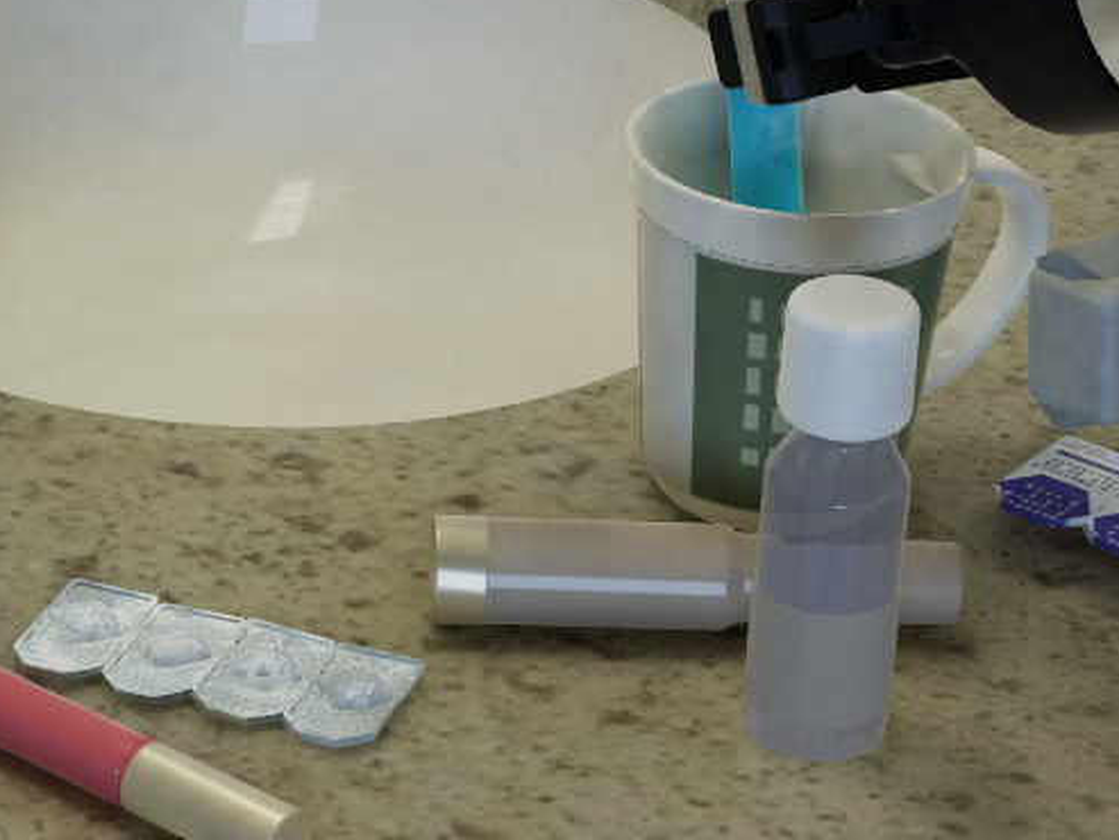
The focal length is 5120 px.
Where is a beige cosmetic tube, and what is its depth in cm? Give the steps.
Location: (638, 561)
Edges: (591, 626), (594, 520)
Size in pixels = sqrt((594 - 591)**2 + (626 - 520)**2) = 106 px
Physical size ~ 2.7 cm
Depth = focal length * physical size / size in pixels = 5120 * 2.7 / 106 = 130.4 cm
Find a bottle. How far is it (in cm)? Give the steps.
Location: (825, 486)
Edges: (751, 588), (900, 603)
Size in pixels = sqrt((900 - 751)**2 + (603 - 588)**2) = 150 px
Physical size ~ 3.7 cm
Depth = focal length * physical size / size in pixels = 5120 * 3.7 / 150 = 126.3 cm
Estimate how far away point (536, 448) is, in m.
1.41
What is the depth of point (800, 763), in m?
1.27
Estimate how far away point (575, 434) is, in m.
1.42
